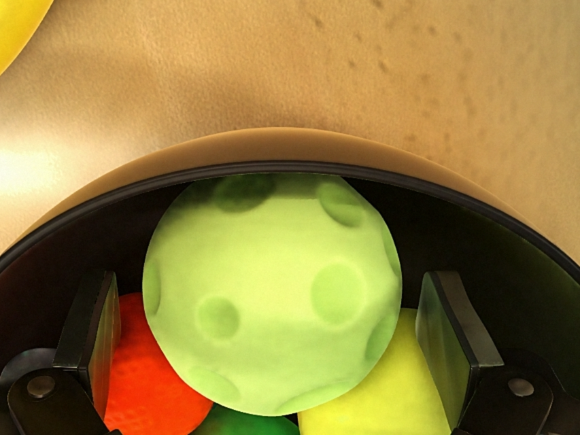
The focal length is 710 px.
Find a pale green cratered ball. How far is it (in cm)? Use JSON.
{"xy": [260, 319], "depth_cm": 15.0}
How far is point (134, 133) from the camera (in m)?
0.200
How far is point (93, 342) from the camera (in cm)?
15.0
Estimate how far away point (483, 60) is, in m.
0.186
